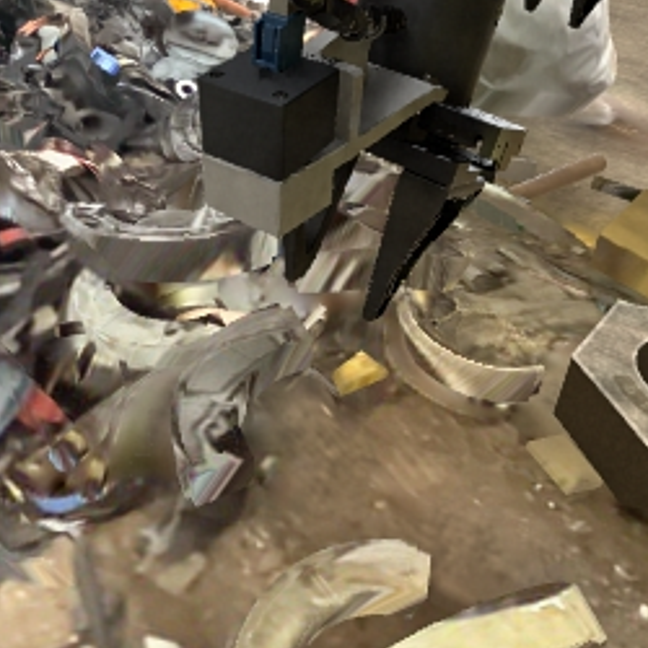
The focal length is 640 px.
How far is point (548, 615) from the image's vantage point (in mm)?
209

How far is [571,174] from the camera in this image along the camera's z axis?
0.625 metres

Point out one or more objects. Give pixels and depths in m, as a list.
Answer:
- beige half ring (327, 597): 0.231 m

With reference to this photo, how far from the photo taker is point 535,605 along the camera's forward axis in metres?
0.212

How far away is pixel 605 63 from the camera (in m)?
0.784

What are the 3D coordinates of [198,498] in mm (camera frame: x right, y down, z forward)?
(-53, 74, 262)

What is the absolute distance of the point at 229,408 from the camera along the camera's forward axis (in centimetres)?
28.6

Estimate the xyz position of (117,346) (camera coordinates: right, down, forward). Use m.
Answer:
(-0.106, 0.011, 0.321)

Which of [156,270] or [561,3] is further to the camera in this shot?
[561,3]

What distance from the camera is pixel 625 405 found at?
1.022ft

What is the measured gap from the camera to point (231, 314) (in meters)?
0.368

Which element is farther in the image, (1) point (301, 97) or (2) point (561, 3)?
(2) point (561, 3)

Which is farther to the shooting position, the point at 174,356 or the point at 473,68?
the point at 174,356

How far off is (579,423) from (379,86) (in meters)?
0.231

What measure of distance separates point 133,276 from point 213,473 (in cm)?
14.1

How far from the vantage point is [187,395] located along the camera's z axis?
28.9cm

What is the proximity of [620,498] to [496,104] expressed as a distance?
63.4cm

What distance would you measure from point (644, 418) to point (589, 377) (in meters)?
0.039
